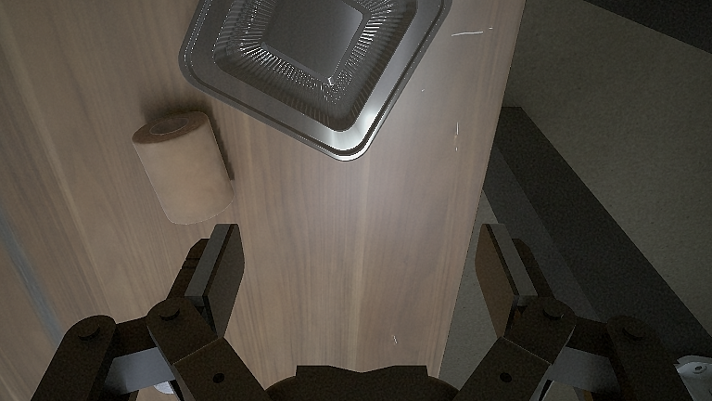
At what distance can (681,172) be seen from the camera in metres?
1.42

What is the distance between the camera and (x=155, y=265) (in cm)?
47.6

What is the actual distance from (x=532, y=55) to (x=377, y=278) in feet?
3.22

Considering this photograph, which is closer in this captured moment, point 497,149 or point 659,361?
point 659,361

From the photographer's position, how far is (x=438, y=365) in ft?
1.87

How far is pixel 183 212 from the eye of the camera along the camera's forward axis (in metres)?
0.37

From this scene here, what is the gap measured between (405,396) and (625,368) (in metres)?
0.05

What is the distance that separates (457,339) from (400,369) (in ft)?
6.13

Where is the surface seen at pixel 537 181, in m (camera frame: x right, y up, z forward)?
(0.379, 0.040, 0.941)

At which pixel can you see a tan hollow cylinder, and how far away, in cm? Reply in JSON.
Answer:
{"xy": [178, 171], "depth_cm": 34.7}

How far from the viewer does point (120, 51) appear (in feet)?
1.16

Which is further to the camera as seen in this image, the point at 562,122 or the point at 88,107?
the point at 562,122

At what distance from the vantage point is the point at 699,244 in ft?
5.19

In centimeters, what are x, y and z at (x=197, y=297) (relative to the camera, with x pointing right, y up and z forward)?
(-4.4, -2.7, 12.5)

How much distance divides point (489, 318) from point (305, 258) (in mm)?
1492

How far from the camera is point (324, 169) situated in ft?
1.36

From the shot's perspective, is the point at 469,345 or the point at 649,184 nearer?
the point at 649,184

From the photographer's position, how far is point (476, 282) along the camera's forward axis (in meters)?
1.68
